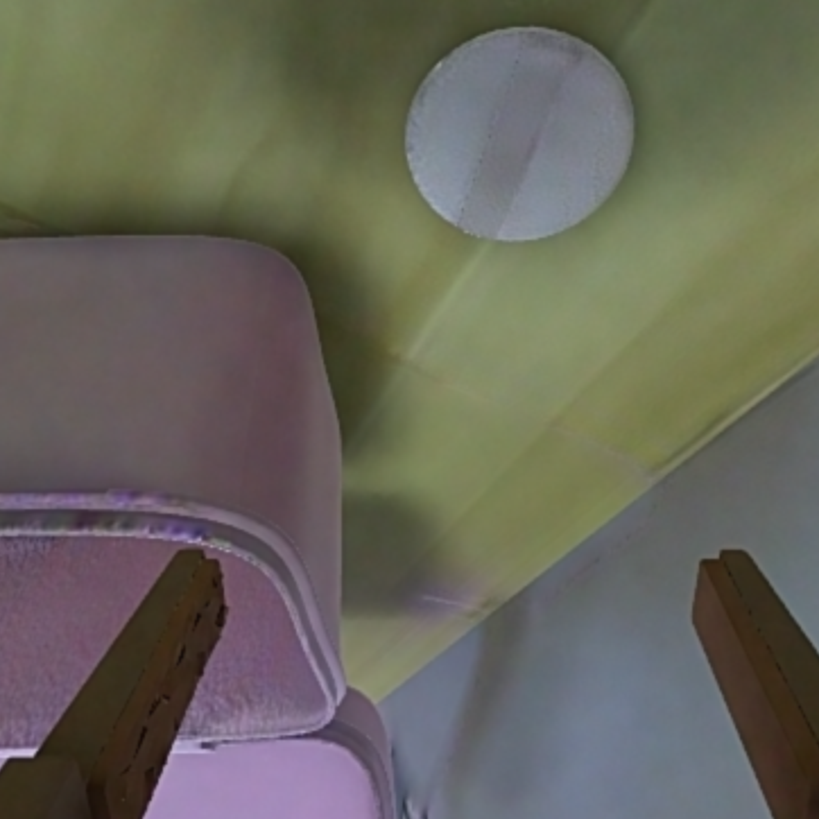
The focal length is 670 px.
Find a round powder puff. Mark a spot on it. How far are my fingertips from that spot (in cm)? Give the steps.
Where the fingertips would meet: at (462, 591), depth: about 10.4 cm
Round powder puff: at (501, 173), depth: about 17.0 cm
Ahead = object depth - fingertip depth = 17.0 - 10.4 = 6.6 cm
Right of the fingertips: about 1.0 cm
Down from the fingertips: about -7.8 cm
Straight-line distance = sqrt(ahead^2 + right^2 + down^2) = sqrt(6.6^2 + 1.0^2 + (-7.8)^2) = 10.3 cm
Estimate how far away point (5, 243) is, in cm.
18.6
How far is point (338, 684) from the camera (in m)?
0.18
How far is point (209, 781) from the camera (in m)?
0.24
